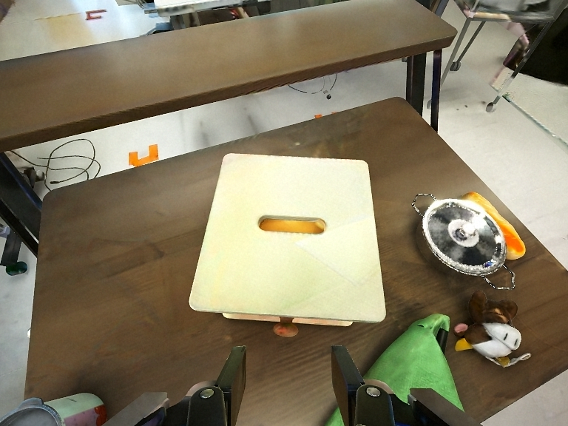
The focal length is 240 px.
From the viewpoint of this photo, the silver metal pot at pixel 444,266 is 11.1 inches away.
The distance between the camera and the wooden box at pixel 293,191 comes out to 8.8 inches.
Pixel 191,350 lies at roughly 10.2 inches from the camera.
The range offset of pixel 46,189 beyond the silver pot lid at pixel 475,244 is 35.6 inches.
From where the picture was taken, pixel 231,334 is about 10.5 inches away.
The depth of pixel 471,176 is 14.5 inches.
As the crow flies, pixel 191,350 to the wooden box at pixel 293,191 is 8.1 inches.
The distance between the lens and pixel 214,42 is 12.3 inches.
